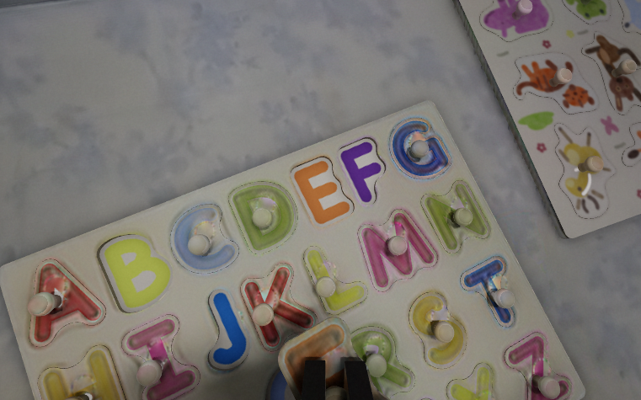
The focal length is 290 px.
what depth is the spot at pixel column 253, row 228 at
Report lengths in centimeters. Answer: About 18.9 centimeters
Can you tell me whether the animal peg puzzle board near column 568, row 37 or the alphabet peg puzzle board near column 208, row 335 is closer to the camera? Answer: The alphabet peg puzzle board
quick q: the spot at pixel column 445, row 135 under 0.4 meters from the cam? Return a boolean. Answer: True
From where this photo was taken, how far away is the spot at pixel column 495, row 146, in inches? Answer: About 9.0 inches
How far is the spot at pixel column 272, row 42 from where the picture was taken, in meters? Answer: About 0.223 meters
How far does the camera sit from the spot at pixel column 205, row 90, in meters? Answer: About 0.210 meters
